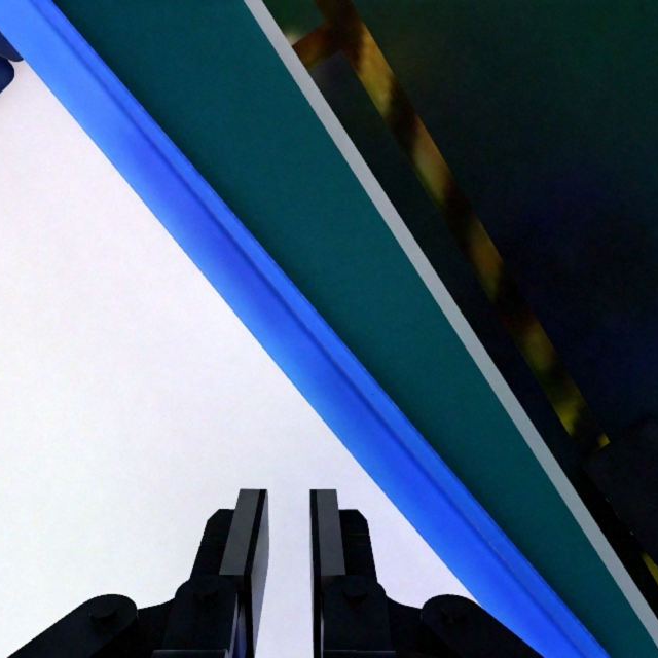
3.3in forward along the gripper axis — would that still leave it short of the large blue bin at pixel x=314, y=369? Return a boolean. true
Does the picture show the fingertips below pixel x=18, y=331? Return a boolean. true
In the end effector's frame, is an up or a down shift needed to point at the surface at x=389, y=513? down
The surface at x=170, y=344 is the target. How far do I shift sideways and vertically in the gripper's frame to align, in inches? left 2.9in; down 1.0in
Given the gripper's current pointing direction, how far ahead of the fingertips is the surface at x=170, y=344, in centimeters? 22.2cm
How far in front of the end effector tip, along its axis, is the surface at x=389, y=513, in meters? 0.188m
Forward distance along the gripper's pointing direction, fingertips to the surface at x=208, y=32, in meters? 0.267m
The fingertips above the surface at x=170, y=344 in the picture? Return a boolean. false
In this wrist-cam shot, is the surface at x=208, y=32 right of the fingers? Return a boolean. false
